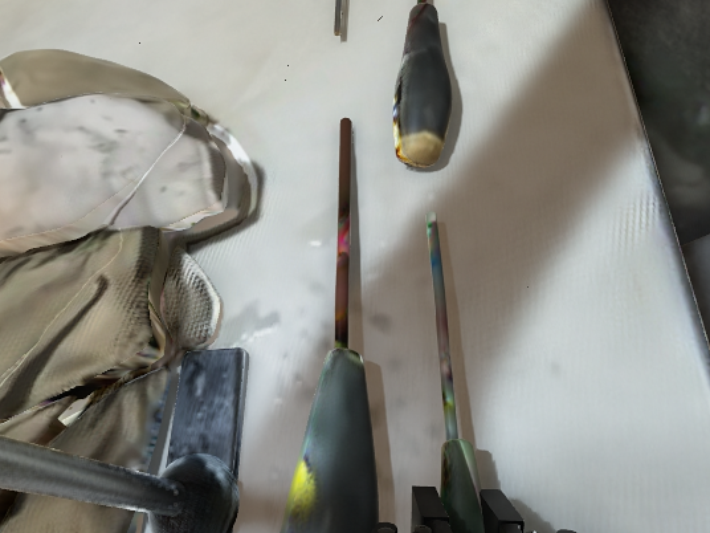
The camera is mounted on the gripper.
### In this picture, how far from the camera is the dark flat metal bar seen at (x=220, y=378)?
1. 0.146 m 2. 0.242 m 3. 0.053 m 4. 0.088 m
2.

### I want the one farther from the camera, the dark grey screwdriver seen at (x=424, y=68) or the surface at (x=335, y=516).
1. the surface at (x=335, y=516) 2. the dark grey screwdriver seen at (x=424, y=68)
2.

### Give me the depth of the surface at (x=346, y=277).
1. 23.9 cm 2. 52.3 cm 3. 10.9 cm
1.

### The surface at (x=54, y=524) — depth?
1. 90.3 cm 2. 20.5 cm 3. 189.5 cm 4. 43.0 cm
2.

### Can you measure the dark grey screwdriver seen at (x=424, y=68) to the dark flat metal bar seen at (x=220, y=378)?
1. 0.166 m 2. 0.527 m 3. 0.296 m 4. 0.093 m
1.

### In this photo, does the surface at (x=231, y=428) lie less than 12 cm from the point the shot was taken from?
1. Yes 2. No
2.

